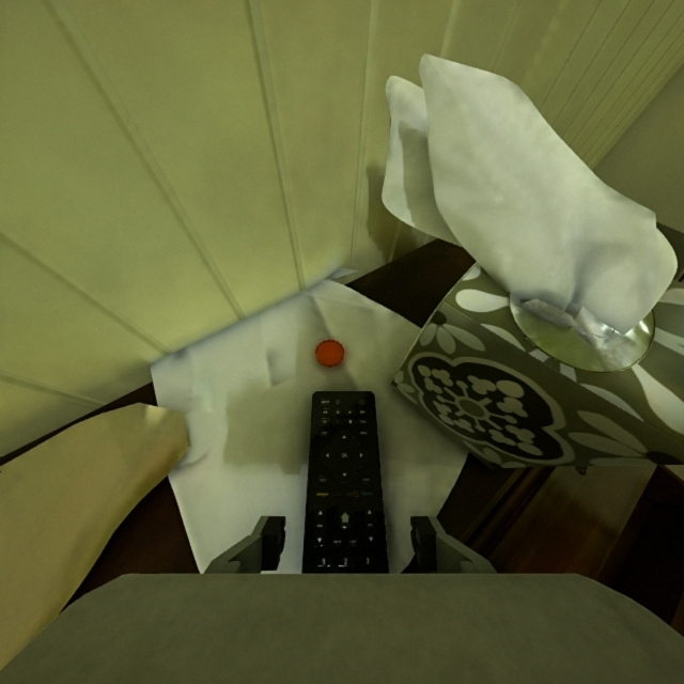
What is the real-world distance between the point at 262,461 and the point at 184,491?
0.062 meters

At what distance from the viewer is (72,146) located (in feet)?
0.366

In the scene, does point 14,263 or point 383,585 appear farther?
point 14,263

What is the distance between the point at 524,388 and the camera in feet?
0.367

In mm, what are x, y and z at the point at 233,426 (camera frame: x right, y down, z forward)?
(-100, 78, 202)

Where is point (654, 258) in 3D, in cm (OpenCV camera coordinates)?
(12.7, -3.4, 8.9)

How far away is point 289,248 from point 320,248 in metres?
0.041

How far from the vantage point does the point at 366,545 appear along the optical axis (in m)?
0.143

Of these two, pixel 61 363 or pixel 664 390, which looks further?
pixel 61 363

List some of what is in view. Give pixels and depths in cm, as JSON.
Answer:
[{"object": "black remote control", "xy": [344, 548], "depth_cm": 14.2}, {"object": "orange disc", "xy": [326, 354], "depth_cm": 23.8}, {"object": "white tissue", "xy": [465, 177], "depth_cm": 10.3}]

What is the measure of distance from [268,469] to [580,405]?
0.677ft

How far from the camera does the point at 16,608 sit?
13.9 centimetres

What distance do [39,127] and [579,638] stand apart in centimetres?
28.9

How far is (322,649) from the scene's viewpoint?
0.064 m

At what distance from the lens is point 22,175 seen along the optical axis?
0.358 feet

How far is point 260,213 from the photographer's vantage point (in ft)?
0.619

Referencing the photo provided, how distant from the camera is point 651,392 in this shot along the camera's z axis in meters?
0.091

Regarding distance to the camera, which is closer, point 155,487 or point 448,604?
point 448,604
